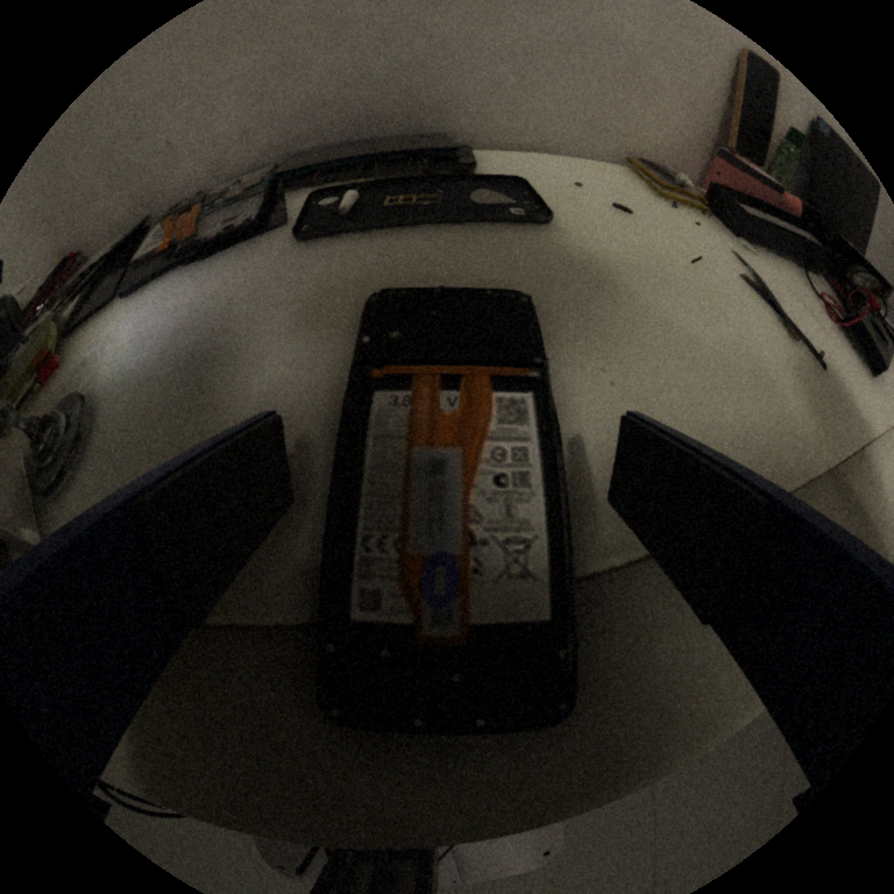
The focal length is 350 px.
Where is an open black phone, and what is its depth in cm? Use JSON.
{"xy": [412, 573], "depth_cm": 9.0}
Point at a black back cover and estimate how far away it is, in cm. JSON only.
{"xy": [370, 210], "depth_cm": 19.0}
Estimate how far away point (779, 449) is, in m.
0.117
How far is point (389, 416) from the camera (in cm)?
11.2
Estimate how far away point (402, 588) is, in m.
0.089
